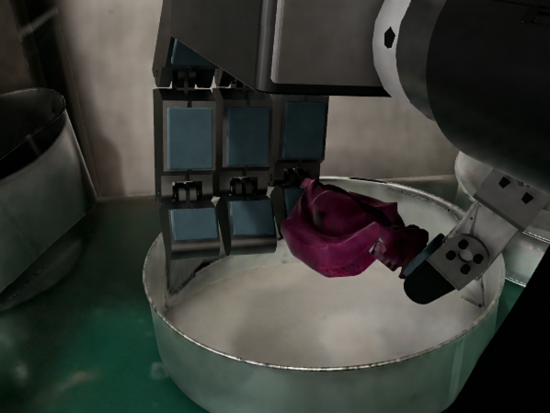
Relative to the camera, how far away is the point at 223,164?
1.134ft

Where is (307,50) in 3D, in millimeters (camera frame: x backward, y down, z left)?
(-173, -40, -8)

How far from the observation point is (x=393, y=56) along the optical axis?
0.168 meters

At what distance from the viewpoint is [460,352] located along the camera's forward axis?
389mm

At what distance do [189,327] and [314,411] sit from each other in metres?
0.140

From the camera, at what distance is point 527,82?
0.117 m

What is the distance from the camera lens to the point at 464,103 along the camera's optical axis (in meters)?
0.136

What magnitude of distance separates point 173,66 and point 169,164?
4.6 cm

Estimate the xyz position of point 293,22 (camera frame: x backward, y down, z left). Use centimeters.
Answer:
(-16.9, -4.6, -0.5)

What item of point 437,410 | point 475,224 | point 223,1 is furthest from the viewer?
point 437,410

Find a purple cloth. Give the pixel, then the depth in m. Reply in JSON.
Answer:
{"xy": [336, 232], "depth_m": 0.309}

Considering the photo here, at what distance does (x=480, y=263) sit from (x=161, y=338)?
0.226 m

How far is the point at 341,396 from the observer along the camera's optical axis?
0.370 metres

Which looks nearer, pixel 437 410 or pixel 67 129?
pixel 437 410

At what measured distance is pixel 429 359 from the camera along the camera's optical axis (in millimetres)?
373

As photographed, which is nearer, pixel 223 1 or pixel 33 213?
pixel 223 1

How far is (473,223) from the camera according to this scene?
0.275 m
